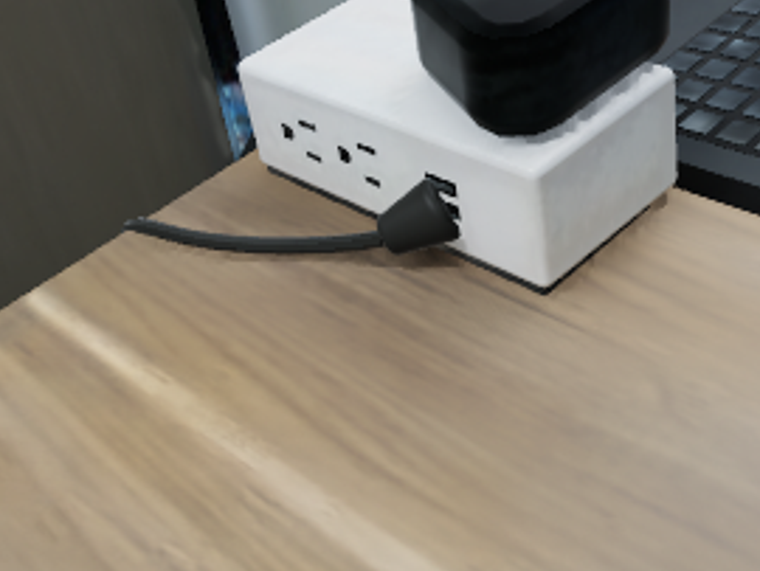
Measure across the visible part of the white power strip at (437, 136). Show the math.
Real size ≈ 15.3 cm
Edges: (242, 84), (661, 196)
Apparent size = √((661 − 242)² + (196 − 84)²) = 434 px
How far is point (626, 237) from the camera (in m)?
0.387
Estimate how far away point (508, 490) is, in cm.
31.2
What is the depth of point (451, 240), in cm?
38.1
